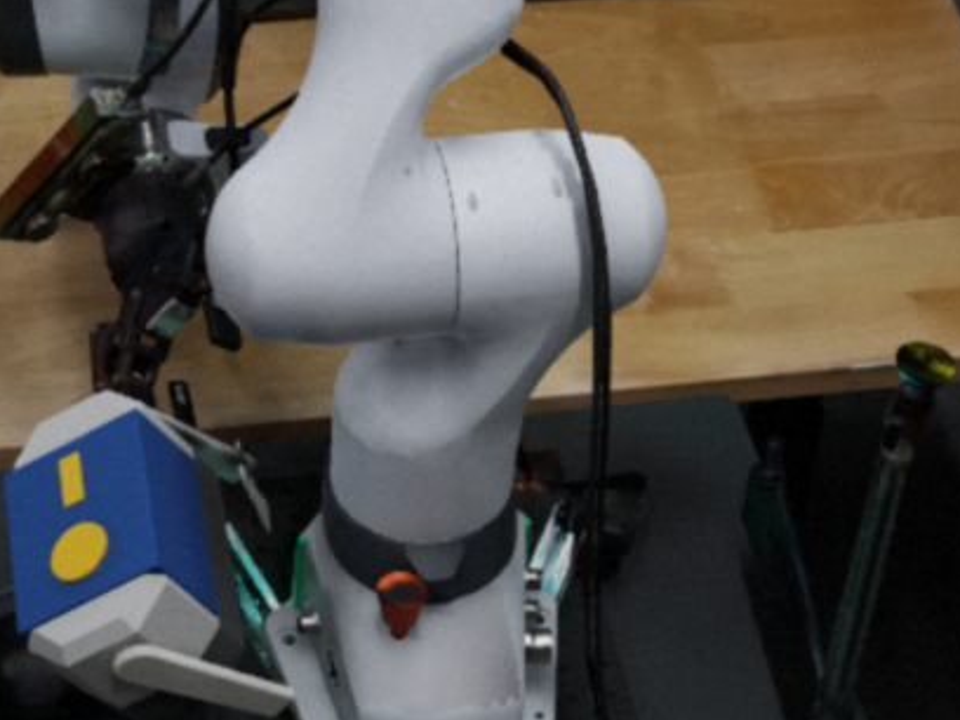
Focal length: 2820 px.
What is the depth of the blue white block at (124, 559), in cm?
171.3
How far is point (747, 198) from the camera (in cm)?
217.9
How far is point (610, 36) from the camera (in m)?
2.32
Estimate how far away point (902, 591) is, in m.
2.86
